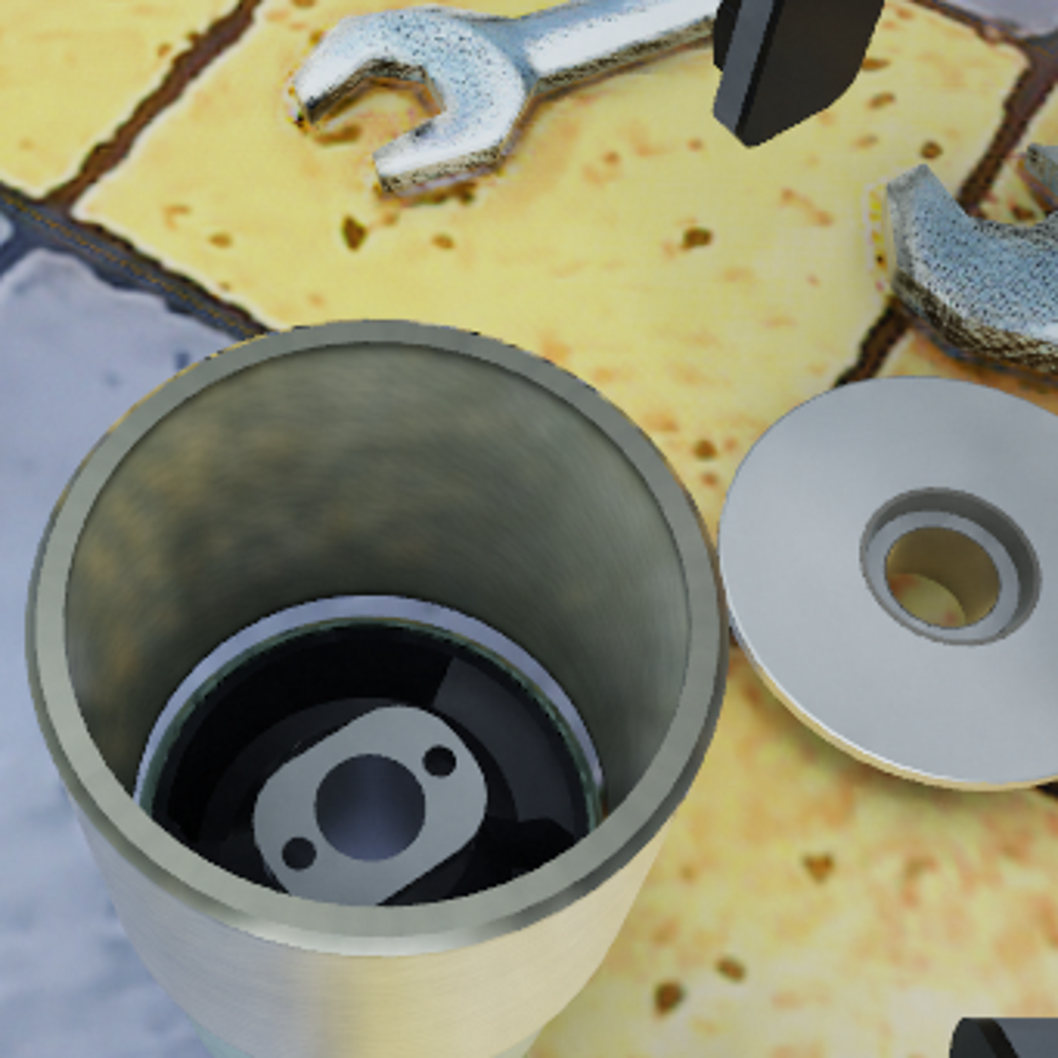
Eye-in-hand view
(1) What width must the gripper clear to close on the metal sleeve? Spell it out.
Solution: Sixty-seven millimetres
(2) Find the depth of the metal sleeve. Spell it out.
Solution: Two hundred nine millimetres
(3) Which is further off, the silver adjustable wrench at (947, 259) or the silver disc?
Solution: The silver adjustable wrench
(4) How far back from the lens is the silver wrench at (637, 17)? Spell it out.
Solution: Three hundred fifty-eight millimetres
